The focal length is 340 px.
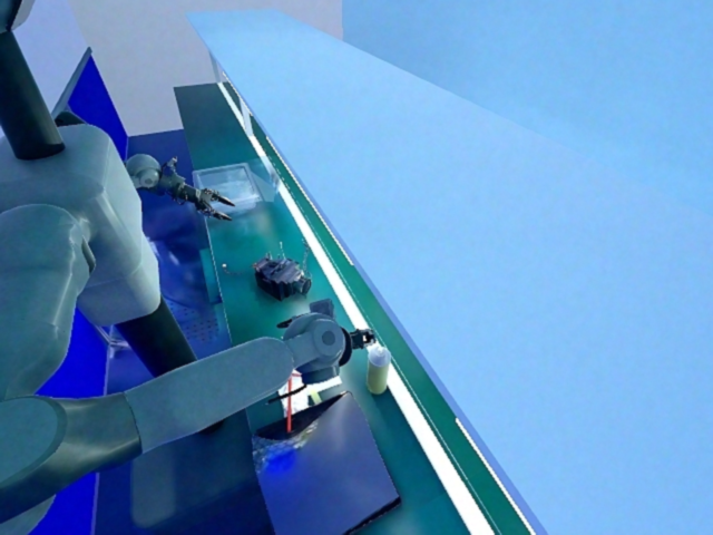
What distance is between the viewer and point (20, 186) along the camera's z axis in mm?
531

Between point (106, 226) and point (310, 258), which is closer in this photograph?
point (106, 226)

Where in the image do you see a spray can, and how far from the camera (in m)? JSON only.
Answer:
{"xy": [375, 369], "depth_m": 0.942}

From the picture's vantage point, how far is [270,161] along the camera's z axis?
2.16m

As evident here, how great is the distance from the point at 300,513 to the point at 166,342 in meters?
0.56

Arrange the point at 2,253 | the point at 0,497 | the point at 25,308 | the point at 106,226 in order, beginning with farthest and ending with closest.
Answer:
the point at 106,226 → the point at 2,253 → the point at 25,308 → the point at 0,497

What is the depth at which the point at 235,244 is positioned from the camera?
154.5 cm

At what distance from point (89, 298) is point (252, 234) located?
91.3 centimetres

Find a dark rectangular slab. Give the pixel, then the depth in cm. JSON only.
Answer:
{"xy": [323, 455], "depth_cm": 86.5}

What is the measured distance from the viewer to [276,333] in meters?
1.19

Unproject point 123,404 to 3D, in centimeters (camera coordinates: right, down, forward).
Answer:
(-24.1, 14.1, 35.2)

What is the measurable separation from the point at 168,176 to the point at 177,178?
27 mm

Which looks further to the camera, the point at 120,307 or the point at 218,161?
the point at 218,161

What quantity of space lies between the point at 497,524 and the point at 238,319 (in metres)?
0.97

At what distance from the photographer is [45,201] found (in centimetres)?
53.3

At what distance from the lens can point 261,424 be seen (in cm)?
96.6

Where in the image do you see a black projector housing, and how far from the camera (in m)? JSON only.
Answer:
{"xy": [269, 274], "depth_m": 1.263}

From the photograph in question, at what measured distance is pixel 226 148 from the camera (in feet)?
7.46

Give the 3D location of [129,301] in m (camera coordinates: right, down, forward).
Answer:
(-0.509, 0.076, 0.764)

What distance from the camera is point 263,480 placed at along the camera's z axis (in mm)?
838
